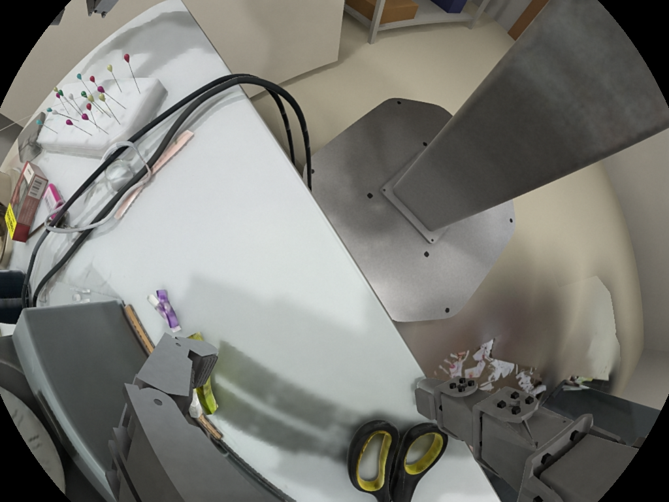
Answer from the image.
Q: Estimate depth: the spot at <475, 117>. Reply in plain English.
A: It's roughly 230 millimetres from the lens.
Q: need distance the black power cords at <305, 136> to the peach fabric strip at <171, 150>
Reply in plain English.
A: That's roughly 139 millimetres.
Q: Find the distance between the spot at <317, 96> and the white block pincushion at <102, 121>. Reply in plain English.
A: Somewhere around 1071 millimetres.
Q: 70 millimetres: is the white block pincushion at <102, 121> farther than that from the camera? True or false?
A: True
